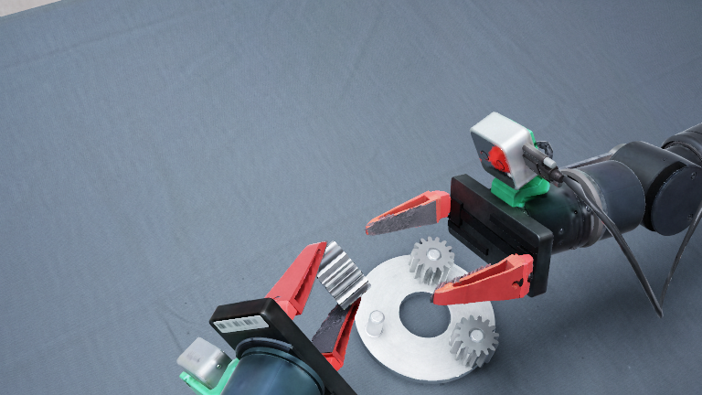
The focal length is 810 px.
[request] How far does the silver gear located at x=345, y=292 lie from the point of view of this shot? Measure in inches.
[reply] 21.8 in
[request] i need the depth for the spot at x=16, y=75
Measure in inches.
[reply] 36.4 in
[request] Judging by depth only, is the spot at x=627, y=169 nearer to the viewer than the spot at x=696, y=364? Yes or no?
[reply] Yes
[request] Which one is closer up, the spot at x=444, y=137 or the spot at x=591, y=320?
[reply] The spot at x=591, y=320
